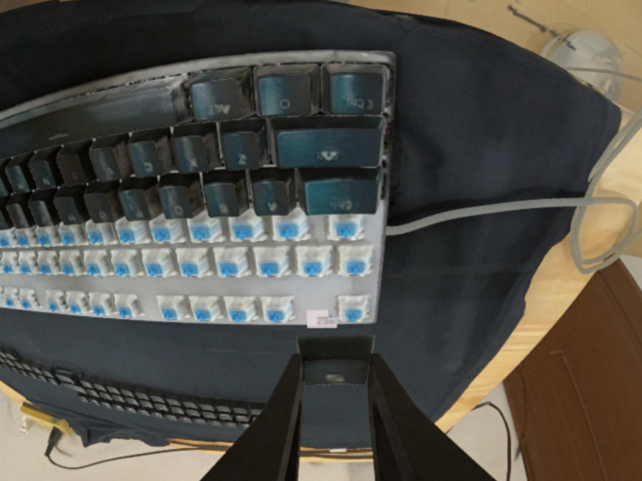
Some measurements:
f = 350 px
How far is it from the fingertips to the grey keyboard cable at (x=629, y=133) (millimetres)?
roughly 187 millimetres
How far is it from the fingertips to the keycap at (x=267, y=183) (millimetres)?
roughly 69 millimetres
